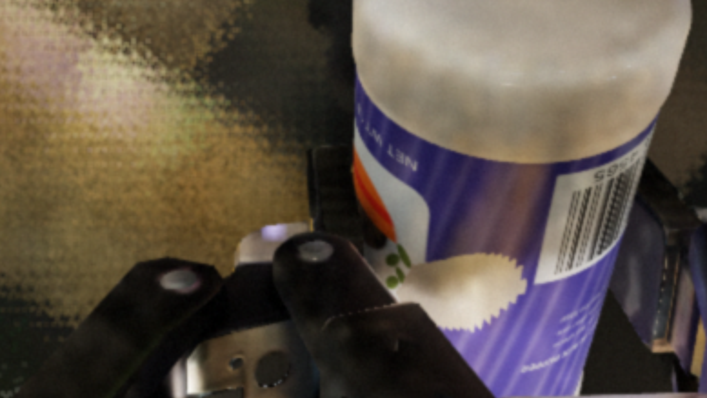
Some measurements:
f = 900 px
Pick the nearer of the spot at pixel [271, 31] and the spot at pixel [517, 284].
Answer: the spot at pixel [517, 284]
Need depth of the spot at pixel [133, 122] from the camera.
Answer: 20.1 cm
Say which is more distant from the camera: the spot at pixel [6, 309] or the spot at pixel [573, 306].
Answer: the spot at pixel [6, 309]
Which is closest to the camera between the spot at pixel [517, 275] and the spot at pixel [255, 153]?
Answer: the spot at pixel [517, 275]
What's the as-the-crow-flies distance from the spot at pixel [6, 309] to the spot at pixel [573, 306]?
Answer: 16.0 cm
